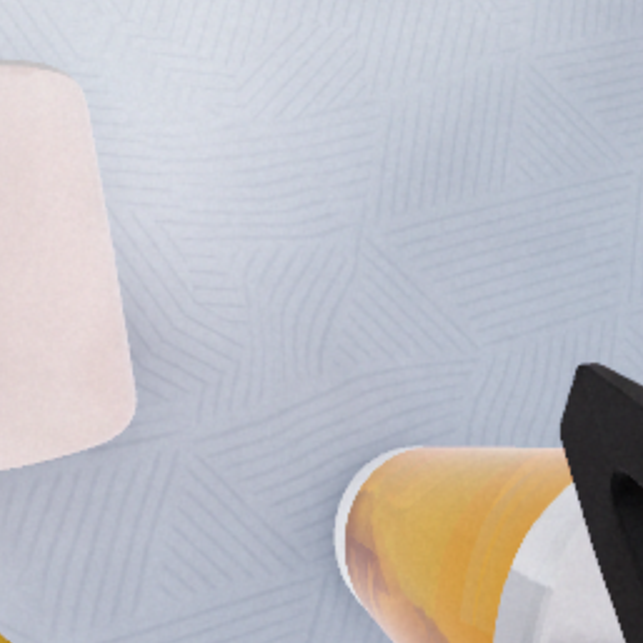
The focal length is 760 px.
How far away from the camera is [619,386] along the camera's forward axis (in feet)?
0.342

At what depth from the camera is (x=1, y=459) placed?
7.23 inches

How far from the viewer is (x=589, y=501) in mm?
113

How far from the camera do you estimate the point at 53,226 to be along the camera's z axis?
0.618 feet

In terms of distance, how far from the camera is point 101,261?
0.664 feet

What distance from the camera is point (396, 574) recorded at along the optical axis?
8.11 inches

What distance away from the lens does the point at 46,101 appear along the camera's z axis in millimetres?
191
